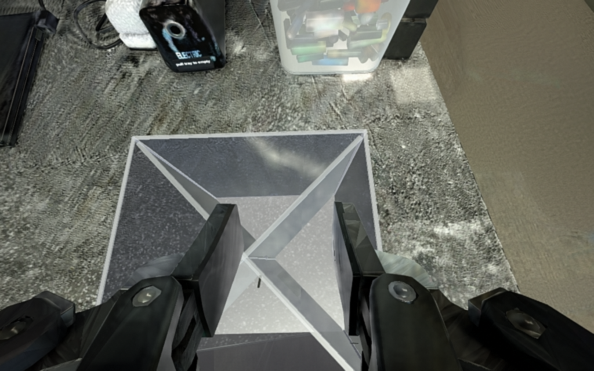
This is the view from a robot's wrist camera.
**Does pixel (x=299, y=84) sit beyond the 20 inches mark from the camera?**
no

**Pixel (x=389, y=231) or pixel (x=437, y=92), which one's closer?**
pixel (x=389, y=231)

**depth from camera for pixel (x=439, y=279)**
10 inches

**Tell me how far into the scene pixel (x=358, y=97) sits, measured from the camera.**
13 inches

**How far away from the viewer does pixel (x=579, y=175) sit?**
47 inches

